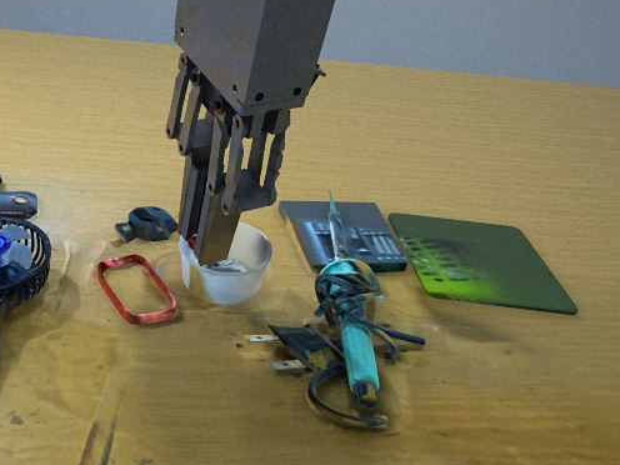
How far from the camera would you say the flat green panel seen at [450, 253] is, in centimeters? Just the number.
58.2
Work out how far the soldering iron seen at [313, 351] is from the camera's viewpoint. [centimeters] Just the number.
43.6
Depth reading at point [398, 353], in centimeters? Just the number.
45.9
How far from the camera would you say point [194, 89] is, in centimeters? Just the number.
37.8
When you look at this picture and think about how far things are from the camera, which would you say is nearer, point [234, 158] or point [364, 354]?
point [234, 158]
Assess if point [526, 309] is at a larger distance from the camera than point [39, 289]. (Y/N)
Y
